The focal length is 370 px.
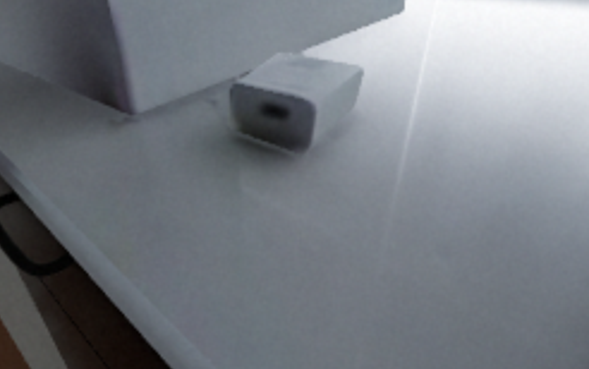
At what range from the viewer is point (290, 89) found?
14.0 centimetres

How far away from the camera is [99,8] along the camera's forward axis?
0.14 m

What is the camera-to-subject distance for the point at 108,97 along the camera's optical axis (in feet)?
0.56

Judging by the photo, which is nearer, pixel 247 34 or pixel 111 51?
pixel 111 51

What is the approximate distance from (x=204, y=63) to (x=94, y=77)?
5.5 cm

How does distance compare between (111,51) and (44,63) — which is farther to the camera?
(44,63)

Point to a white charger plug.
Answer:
(283, 113)

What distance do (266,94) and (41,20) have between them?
0.14 meters

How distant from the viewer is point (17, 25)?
194mm

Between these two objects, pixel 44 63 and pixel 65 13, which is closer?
pixel 65 13

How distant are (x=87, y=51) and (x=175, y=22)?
0.04 m

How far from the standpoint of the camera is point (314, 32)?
0.27 meters

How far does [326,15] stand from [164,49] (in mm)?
153

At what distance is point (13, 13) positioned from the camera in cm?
19.2

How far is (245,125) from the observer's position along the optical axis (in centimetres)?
14.9

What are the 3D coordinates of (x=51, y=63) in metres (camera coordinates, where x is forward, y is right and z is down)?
(0.191, -0.135, -0.065)

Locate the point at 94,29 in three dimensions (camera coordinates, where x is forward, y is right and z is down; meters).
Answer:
(0.153, -0.089, -0.067)

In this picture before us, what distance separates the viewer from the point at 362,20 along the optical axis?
0.33 meters
